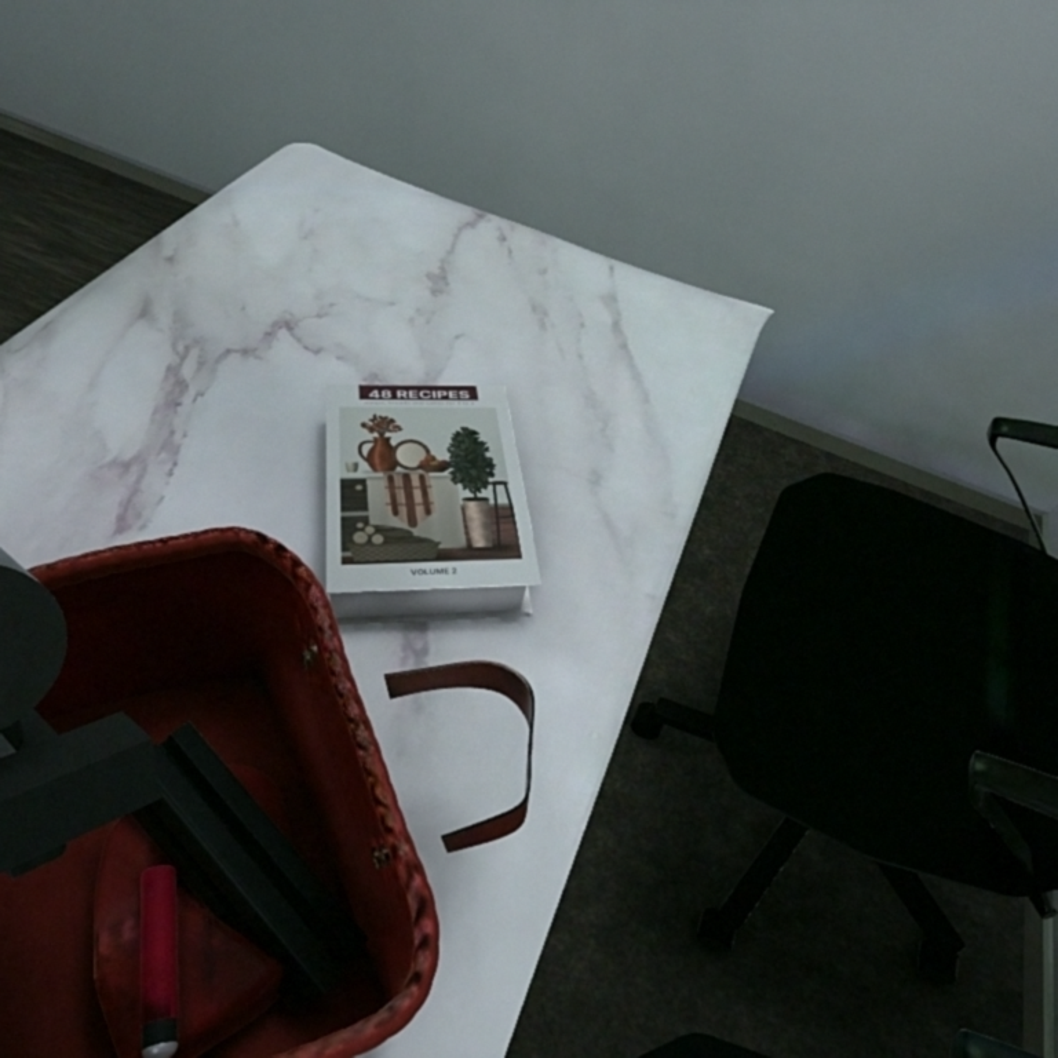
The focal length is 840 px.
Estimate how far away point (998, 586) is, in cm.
112.9
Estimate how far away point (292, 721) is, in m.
0.543
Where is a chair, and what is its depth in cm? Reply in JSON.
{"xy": [919, 712], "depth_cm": 98.3}
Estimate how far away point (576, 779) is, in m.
0.574
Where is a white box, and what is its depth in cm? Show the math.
Location: (453, 485)
Opposite edges: (326, 504), (527, 504)
Size in the image = 527 - 326 = 201 px
True size ~ 15.4 cm
Depth = focal length * true size / size in the image = 840 * 15.4 / 201 = 64.4 cm
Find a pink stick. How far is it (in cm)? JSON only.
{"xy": [157, 929], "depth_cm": 42.0}
